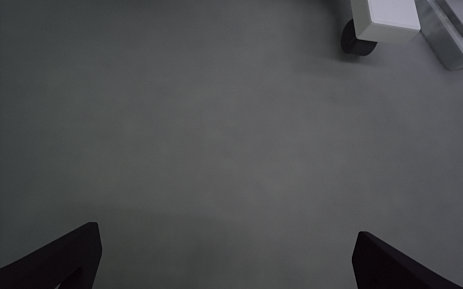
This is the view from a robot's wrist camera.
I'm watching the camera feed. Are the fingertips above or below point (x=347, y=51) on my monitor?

below

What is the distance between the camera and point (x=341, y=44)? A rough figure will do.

39 centimetres

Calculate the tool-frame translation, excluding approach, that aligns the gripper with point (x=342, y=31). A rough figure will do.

right by 13 centimetres, up by 3 centimetres

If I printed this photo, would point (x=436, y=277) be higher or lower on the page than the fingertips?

lower

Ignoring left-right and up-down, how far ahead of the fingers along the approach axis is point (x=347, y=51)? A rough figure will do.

30 centimetres

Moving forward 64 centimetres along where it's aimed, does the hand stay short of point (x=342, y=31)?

no

